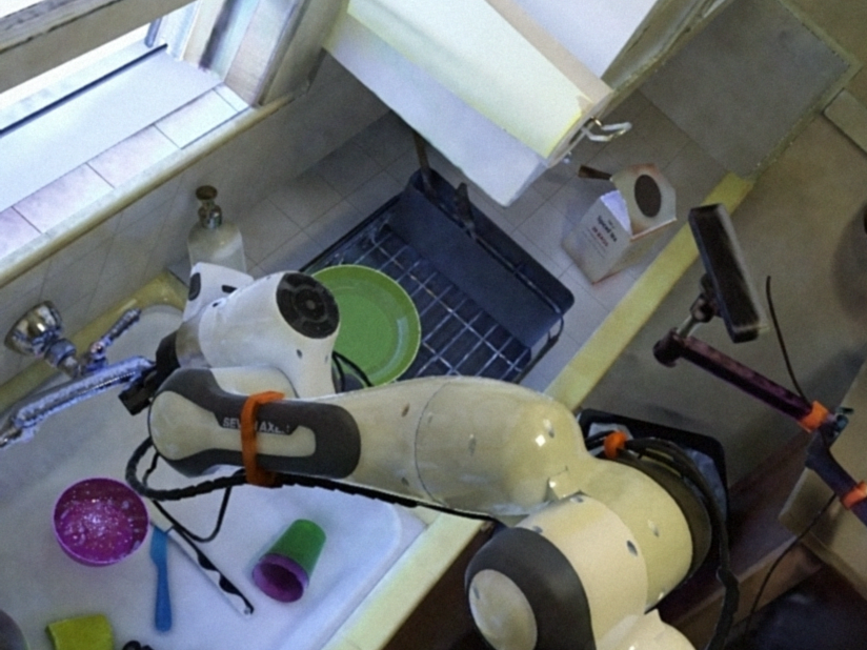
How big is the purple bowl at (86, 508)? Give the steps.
Physical size ~ 12.3 cm
Edge pixels: (57, 541), (142, 499)
Size in the image = sqrt((142 - 57)**2 + (541 - 499)**2) = 95 px
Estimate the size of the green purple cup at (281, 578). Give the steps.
Physical size ~ 7.8 cm
Edge pixels: (255, 565), (305, 590)
Size in the image = sqrt((305 - 255)**2 + (590 - 565)**2) = 56 px
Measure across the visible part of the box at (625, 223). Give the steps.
Physical size ~ 16.4 cm
Edge pixels: (576, 224), (673, 223)
Size in the image = sqrt((673 - 576)**2 + (224 - 223)**2) = 97 px
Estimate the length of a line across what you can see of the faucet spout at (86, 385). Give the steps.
Physical size ~ 16.1 cm
Edge pixels: (9, 422), (146, 357)
Size in the image = sqrt((146 - 9)**2 + (422 - 357)**2) = 152 px
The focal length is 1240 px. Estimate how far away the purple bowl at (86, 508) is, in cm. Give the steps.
Depth = focal length * physical size / size in the image = 1240 * 12.3 / 95 = 160.5 cm
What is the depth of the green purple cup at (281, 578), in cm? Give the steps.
Depth = focal length * physical size / size in the image = 1240 * 7.8 / 56 = 172.7 cm
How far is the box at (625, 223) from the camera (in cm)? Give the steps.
Depth = focal length * physical size / size in the image = 1240 * 16.4 / 97 = 209.6 cm
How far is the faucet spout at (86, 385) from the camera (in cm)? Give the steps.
Depth = focal length * physical size / size in the image = 1240 * 16.1 / 152 = 131.3 cm
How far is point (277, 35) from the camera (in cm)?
148.2
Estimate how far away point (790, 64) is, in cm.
228.7
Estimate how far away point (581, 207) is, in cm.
220.7
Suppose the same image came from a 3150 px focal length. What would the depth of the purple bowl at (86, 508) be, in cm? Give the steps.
Depth = focal length * physical size / size in the image = 3150 * 12.3 / 95 = 407.8 cm
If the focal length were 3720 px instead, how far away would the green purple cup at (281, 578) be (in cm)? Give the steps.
Depth = focal length * physical size / size in the image = 3720 * 7.8 / 56 = 518.1 cm
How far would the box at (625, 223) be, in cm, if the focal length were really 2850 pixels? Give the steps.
Depth = focal length * physical size / size in the image = 2850 * 16.4 / 97 = 481.9 cm
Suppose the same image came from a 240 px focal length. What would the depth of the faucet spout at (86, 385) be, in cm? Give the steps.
Depth = focal length * physical size / size in the image = 240 * 16.1 / 152 = 25.4 cm
